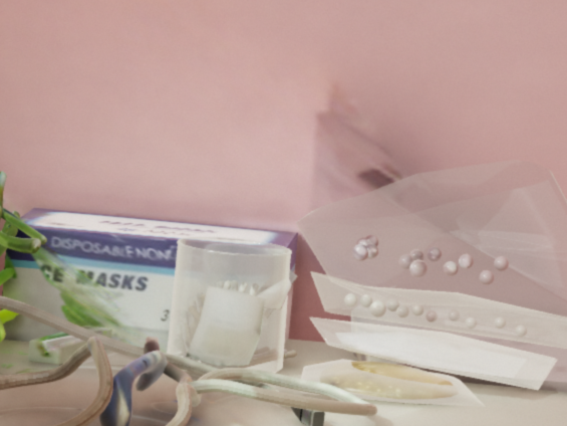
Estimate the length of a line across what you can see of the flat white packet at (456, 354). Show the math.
True size ~ 16.2 cm
Endpoints: (315, 327), (549, 372)
Apparent size = sqrt((549 - 315)**2 + (372 - 327)**2) = 238 px
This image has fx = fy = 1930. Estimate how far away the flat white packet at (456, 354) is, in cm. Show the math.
Depth = focal length * true size / apparent size = 1930 * 16.2 / 238 = 131.4 cm
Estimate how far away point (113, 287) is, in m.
1.34
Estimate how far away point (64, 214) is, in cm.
141.2
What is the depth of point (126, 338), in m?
1.34
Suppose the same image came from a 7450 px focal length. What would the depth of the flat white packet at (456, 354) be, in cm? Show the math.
Depth = focal length * true size / apparent size = 7450 * 16.2 / 238 = 507.1 cm
